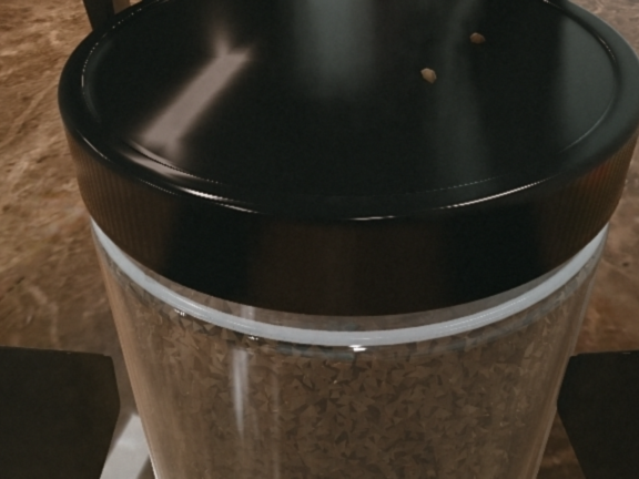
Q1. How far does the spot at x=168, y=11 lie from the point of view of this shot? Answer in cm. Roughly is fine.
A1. Around 13 centimeters.

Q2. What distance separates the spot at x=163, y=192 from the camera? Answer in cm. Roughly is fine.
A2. Around 8 centimeters.

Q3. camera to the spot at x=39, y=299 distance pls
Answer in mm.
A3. Around 201 millimeters.

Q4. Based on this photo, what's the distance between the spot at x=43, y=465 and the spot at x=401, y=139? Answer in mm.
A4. Around 59 millimeters.

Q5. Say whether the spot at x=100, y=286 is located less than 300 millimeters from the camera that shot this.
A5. Yep.

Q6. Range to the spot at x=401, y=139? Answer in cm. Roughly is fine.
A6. Around 9 centimeters.

